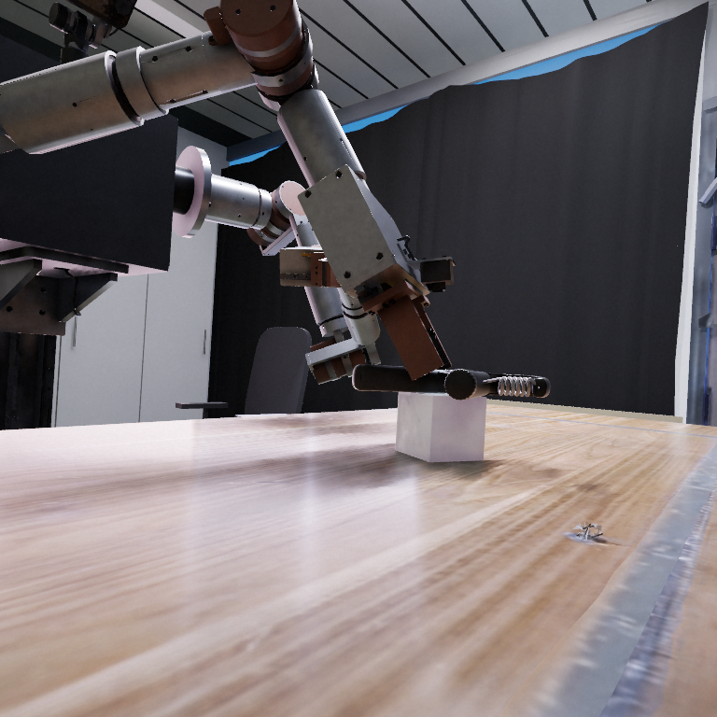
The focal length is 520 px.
the black grip strengthener located at <374, 380> z distance from camera: 41.6 centimetres.
front-most of the point at <43, 681>, the white block located at <449, 435>: The point at <43, 681>.
nearer item, the point at <618, 673> vs the point at <450, 386>: The point at <618, 673>.
Distance (the point at <218, 669>, the black grip strengthener located at <374, 380>): 30.4 centimetres.
additional distance the point at <462, 590> beyond the point at <218, 669>: 5.1 centimetres.
